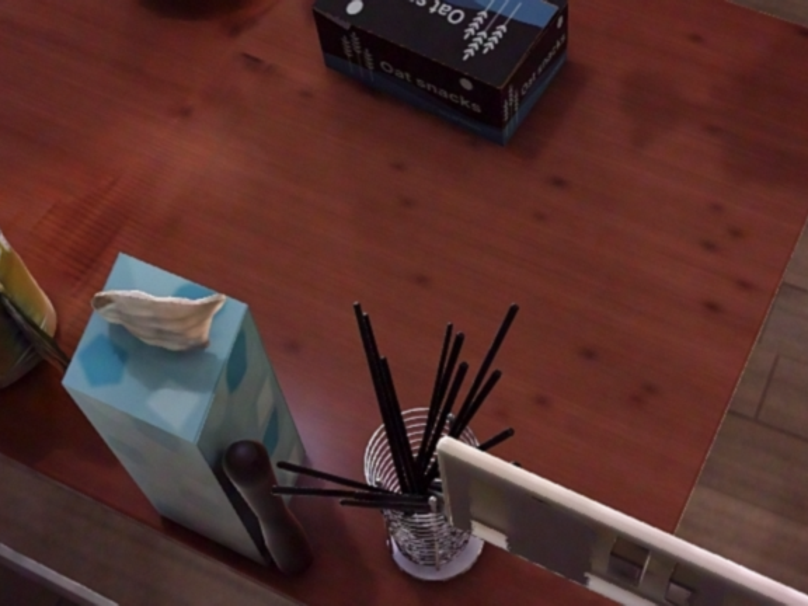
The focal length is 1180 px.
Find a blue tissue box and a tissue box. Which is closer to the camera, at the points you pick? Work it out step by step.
Blue tissue box: pixel (181, 349), depth ≈ 80.0 cm
Tissue box: pixel (219, 526), depth ≈ 95.4 cm
Compare the depths: 80.0 < 95.4
Closer: blue tissue box
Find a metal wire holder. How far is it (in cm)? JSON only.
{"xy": [442, 564], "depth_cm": 99.3}
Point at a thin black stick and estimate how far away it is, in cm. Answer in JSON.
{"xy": [508, 323], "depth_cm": 80.5}
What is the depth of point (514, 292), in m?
1.131
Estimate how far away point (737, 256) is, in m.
1.148
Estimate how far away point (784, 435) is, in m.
1.855
